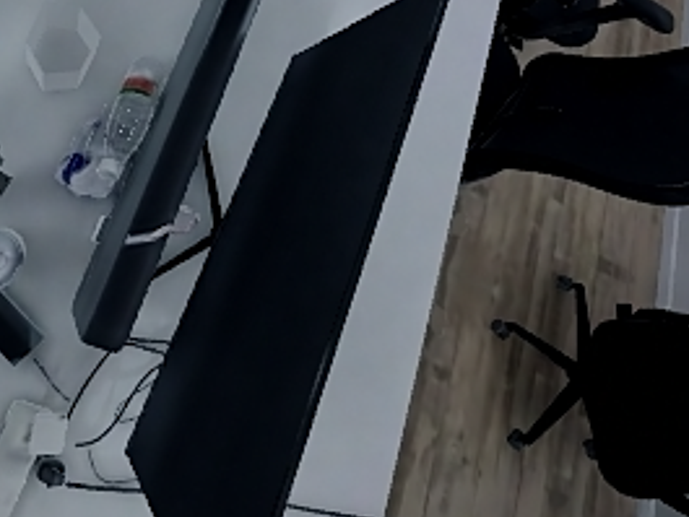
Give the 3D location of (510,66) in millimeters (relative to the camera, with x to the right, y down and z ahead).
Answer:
(491, -603, 1615)

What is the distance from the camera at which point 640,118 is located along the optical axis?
1.324 metres

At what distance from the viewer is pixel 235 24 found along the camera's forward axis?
618 millimetres

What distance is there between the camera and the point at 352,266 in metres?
0.486

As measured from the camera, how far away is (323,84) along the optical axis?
680mm

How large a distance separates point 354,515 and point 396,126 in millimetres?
777

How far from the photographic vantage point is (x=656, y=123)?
1.290 m

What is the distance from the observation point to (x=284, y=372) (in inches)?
20.10

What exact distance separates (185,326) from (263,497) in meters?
0.321

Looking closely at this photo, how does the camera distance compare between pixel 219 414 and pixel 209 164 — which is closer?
pixel 219 414

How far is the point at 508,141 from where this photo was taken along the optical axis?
1.430 meters

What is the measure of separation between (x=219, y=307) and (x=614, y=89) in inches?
47.92

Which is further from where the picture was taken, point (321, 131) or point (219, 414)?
point (321, 131)

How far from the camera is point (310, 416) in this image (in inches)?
18.52

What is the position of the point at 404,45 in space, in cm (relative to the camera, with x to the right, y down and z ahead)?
(6.2, -23.5, 55.0)

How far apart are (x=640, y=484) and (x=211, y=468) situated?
1.735 meters

